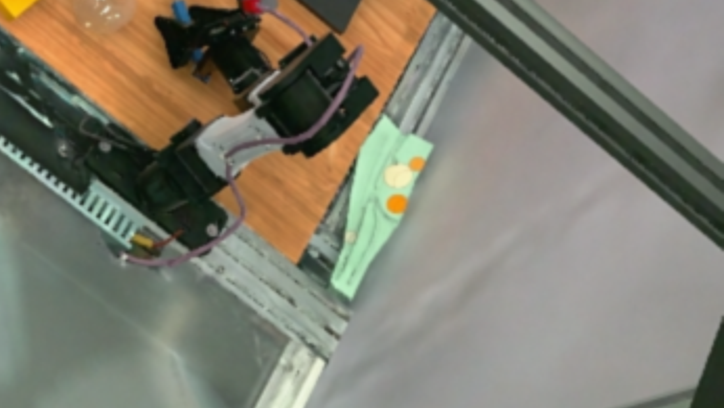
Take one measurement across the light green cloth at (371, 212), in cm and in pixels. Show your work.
True size: about 7.5 cm
Endpoints: (347, 202), (397, 223)
Size in pixels = sqrt((397 - 347)^2 + (223 - 202)^2) = 54 px
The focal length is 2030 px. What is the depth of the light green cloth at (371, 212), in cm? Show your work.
Depth = focal length * true size / size in pixels = 2030 * 7.5 / 54 = 281.9 cm
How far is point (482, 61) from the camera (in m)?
2.875
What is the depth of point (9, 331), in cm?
240.5
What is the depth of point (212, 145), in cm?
239.8
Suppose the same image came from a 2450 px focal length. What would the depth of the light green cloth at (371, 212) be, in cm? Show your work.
Depth = focal length * true size / size in pixels = 2450 * 7.5 / 54 = 340.3 cm
